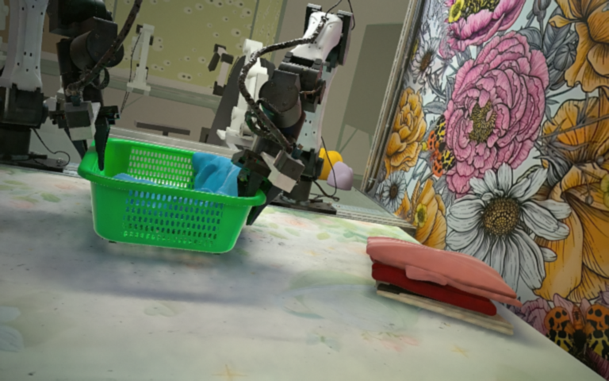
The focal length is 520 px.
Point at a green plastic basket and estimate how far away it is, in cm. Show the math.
Pixel: (104, 203)
Edge pixels: (90, 187), (251, 207)
Apparent size = √((251 − 90)² + (207 − 187)²) = 162 px
Real size ≈ 22.1 cm
Depth = focal length × real size / apparent size = 520 × 22.1 / 162 = 70.9 cm
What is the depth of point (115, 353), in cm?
49.9
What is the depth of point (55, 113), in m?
0.799
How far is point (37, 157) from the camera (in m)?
1.052
